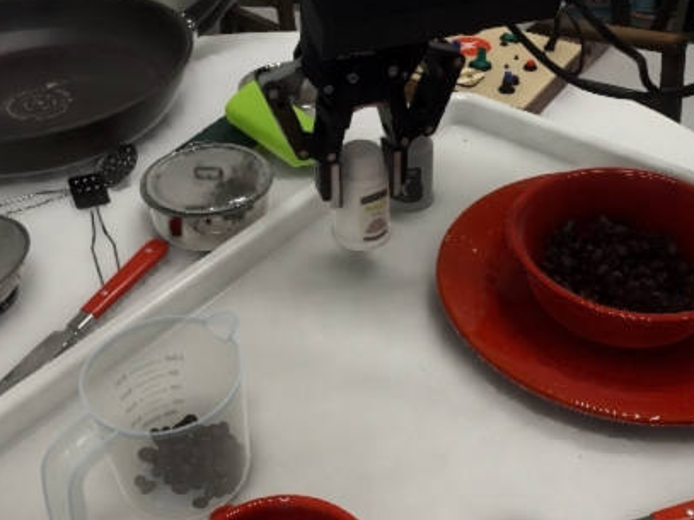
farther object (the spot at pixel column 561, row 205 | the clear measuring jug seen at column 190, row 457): The spot at pixel column 561, row 205.
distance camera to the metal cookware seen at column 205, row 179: 65.8 cm.
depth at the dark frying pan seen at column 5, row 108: 82.4 cm.
